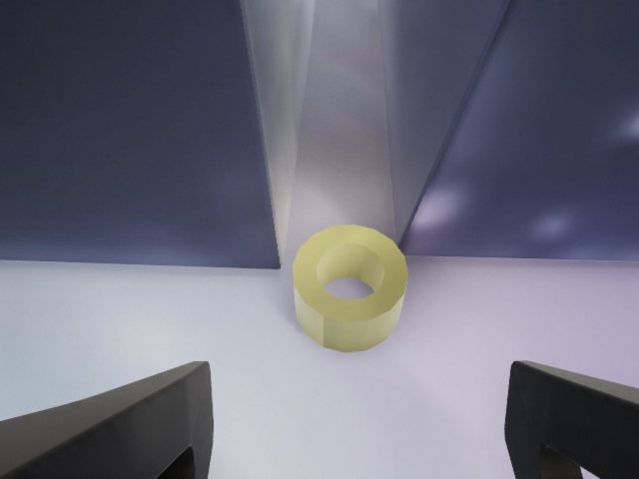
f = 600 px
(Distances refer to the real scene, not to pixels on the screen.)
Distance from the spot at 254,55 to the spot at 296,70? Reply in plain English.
roughly 5.8 cm
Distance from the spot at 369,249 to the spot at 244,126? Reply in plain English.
roughly 4.1 cm
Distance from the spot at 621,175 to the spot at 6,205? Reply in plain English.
roughly 12.2 cm
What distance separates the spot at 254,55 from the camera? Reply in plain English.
Close to 9.2 cm.
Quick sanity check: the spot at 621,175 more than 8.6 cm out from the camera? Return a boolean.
True
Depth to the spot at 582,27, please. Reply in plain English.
Around 8.9 cm.
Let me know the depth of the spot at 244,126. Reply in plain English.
Close to 10.0 cm.
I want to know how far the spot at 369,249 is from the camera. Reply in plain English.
12.6 cm, roughly.
